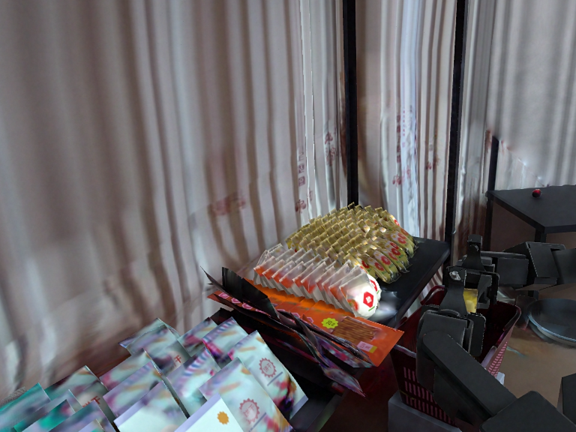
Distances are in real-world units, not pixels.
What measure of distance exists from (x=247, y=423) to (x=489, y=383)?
1.143 ft

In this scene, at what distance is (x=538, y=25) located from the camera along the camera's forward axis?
5.604ft

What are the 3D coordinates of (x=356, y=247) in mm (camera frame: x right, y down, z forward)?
(188, 88, 1250)

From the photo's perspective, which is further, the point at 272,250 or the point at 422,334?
the point at 272,250

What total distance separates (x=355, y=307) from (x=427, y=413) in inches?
16.39

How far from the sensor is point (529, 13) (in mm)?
1695

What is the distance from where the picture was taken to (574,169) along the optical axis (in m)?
1.900

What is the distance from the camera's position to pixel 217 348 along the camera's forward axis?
2.606 feet

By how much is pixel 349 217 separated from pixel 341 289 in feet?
1.600

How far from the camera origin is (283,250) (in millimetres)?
1294

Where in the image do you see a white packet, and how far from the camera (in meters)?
[252,349], 0.795 meters

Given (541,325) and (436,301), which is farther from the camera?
(541,325)

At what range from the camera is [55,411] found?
0.663 meters

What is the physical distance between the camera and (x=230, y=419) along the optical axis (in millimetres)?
642

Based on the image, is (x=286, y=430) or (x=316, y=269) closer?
(x=286, y=430)

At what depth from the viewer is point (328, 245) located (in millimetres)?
1268

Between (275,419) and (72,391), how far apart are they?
13.36 inches

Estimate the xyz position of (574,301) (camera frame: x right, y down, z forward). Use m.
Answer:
(1.135, 0.338, 1.805)
